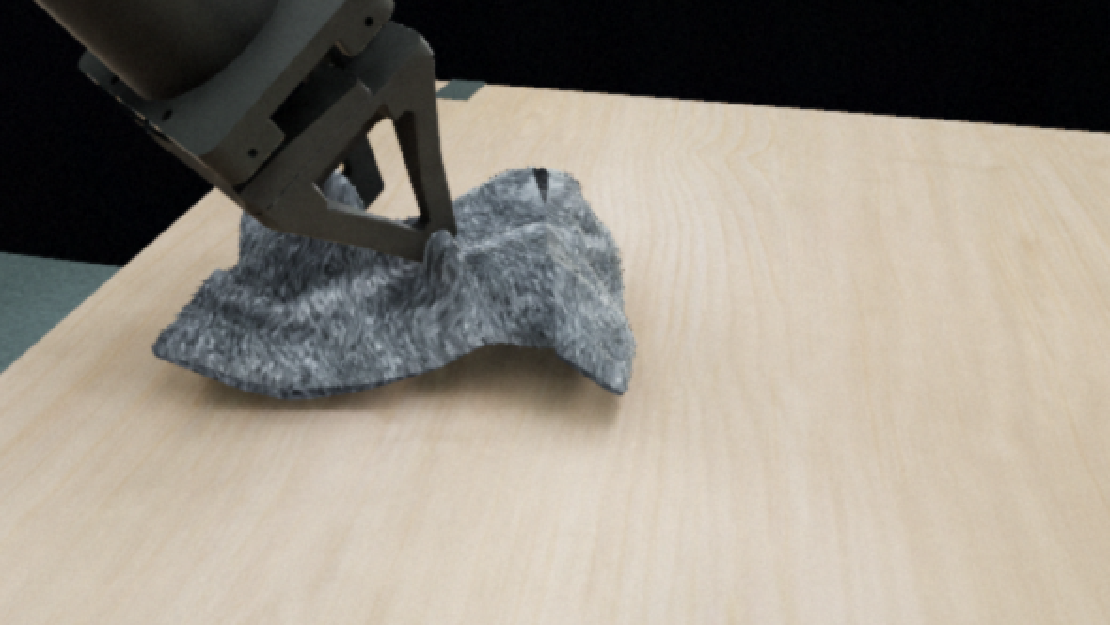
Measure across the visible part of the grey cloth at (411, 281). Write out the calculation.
Physical span ≈ 14.6 cm
Opposite edges: (201, 285), (622, 279)
Apparent span = √((622 − 201)² + (285 − 279)²) = 421 px
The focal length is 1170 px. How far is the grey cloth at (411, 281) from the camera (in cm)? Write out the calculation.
Depth = focal length × physical span / apparent span = 1170 × 14.6 / 421 = 40.6 cm
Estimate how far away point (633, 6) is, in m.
1.611
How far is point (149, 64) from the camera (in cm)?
30.6
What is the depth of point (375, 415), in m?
0.367
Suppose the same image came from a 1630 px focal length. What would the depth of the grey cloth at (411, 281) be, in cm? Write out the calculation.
Depth = focal length × physical span / apparent span = 1630 × 14.6 / 421 = 56.5 cm
